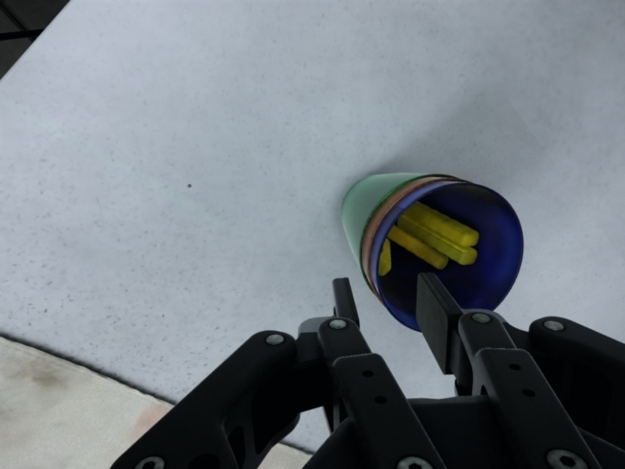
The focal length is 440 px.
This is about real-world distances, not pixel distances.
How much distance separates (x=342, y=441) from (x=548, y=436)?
3.7cm

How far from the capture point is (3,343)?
0.280 m

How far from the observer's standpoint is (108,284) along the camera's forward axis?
288 mm

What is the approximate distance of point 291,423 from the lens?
122 mm

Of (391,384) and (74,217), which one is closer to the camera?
(391,384)

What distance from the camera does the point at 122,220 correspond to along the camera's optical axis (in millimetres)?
278

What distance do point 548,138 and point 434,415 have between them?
29.9cm

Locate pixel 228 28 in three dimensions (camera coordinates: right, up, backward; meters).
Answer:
(-0.050, 0.122, -0.260)

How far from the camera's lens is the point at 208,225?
29.1 centimetres

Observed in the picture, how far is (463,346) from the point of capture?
5.04 inches

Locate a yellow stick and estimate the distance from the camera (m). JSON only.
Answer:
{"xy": [422, 214], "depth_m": 0.266}

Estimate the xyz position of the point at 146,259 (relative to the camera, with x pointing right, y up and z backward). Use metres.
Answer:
(-0.109, -0.017, -0.289)

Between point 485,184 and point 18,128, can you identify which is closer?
point 18,128

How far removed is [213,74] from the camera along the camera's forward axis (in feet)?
0.870

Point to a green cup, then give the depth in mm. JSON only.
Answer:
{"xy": [363, 197], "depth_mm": 254}

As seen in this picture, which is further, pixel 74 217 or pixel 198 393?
pixel 74 217

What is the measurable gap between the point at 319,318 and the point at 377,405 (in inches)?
2.27

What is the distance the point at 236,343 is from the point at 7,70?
101.8cm

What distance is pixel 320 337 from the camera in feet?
0.403
